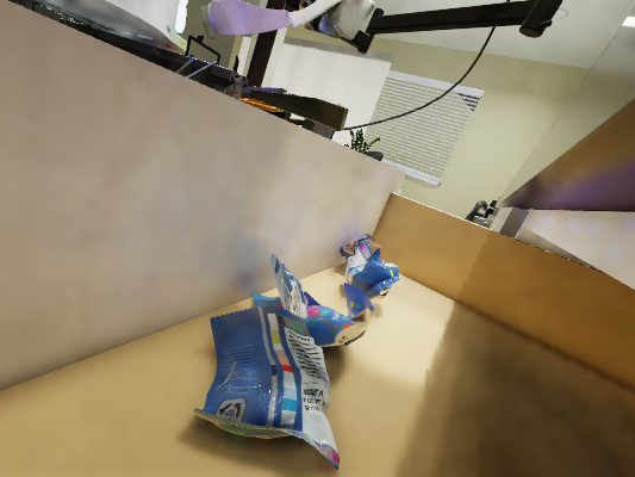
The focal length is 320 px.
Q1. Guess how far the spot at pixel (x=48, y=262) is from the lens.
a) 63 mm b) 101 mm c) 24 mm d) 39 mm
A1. b)

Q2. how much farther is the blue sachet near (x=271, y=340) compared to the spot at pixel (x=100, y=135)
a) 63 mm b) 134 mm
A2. a)

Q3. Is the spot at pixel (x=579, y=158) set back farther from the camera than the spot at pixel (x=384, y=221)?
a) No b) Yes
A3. a)

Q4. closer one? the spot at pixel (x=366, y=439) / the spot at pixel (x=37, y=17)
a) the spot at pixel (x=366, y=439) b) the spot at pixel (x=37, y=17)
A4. b)

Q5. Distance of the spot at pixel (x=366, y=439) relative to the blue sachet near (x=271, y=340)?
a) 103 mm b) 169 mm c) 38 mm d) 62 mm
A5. d)

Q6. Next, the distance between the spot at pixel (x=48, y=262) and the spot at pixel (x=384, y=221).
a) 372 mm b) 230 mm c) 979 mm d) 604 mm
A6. a)

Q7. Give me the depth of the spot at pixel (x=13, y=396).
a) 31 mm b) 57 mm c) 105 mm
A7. c)

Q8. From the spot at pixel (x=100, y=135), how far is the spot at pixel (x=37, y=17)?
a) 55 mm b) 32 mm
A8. b)

